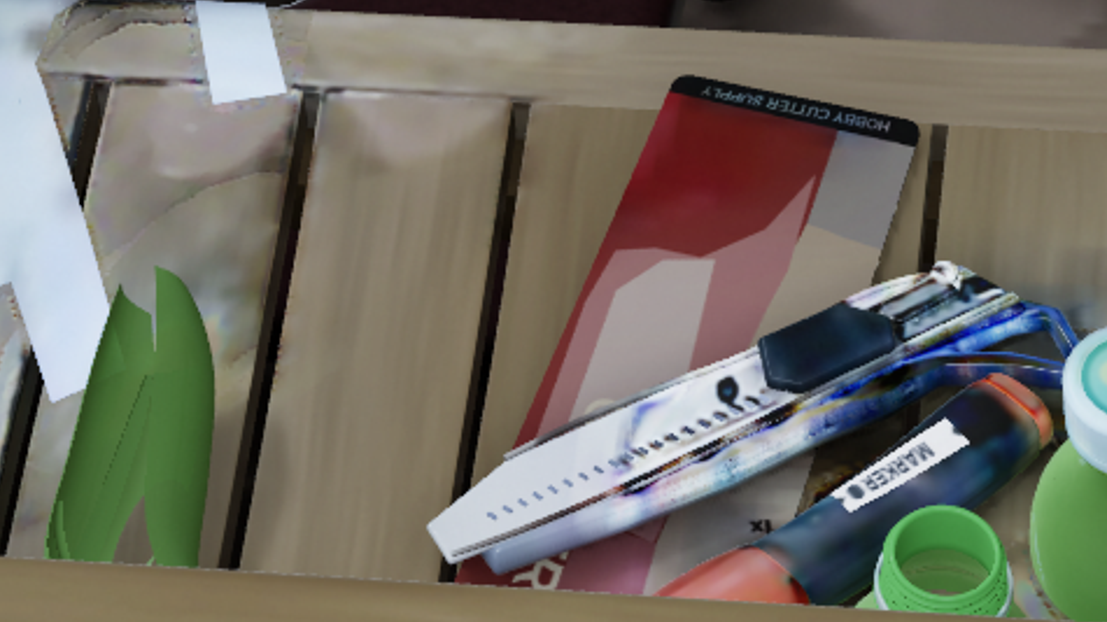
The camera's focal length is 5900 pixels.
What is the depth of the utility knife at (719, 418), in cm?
136.0
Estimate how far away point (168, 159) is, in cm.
140.7
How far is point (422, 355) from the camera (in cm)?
137.0
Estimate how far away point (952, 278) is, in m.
1.353
